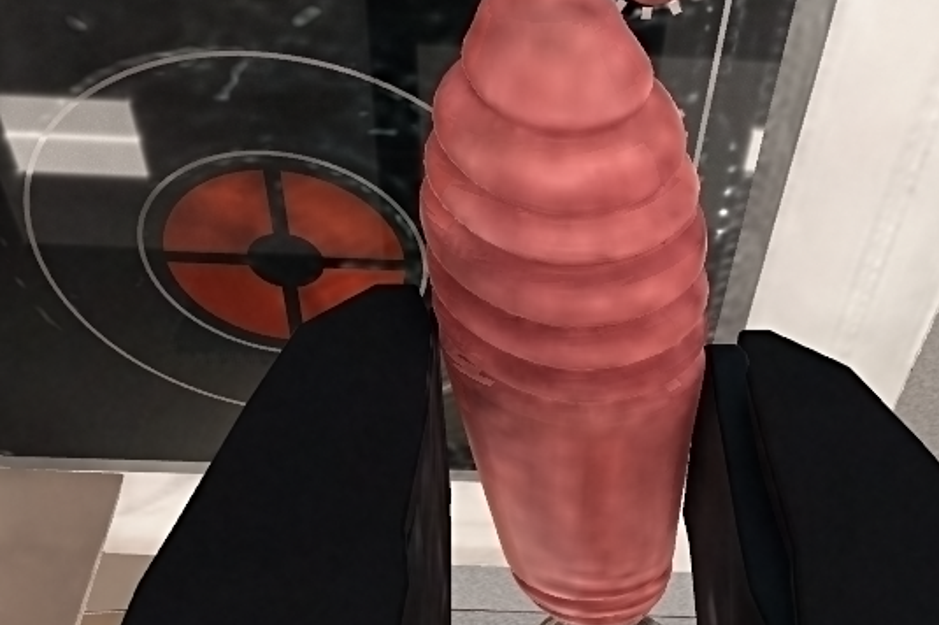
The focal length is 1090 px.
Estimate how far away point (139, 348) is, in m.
0.256
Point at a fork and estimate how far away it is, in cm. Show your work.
Location: (532, 357)
Edge pixels: (444, 361), (705, 352)
Size in the image = √((705 − 444)² + (361 − 352)²) = 261 px
Real size ≈ 2.1 cm
Depth = focal length × real size ÷ size in the image = 1090 × 2.1 ÷ 261 = 8.8 cm
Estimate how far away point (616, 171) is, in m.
0.073
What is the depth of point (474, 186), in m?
0.076
